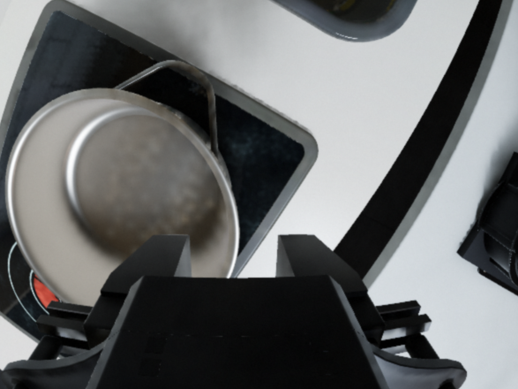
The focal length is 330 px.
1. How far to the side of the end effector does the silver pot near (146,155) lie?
5.0 centimeters to the left
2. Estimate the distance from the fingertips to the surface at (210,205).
Around 7.6 centimeters
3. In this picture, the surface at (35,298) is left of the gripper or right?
Left
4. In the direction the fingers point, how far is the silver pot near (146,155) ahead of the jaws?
Around 7.8 centimeters
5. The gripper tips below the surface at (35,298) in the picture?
No
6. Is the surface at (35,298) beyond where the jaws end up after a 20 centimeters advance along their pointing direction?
No
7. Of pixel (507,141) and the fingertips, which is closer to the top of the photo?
Pixel (507,141)
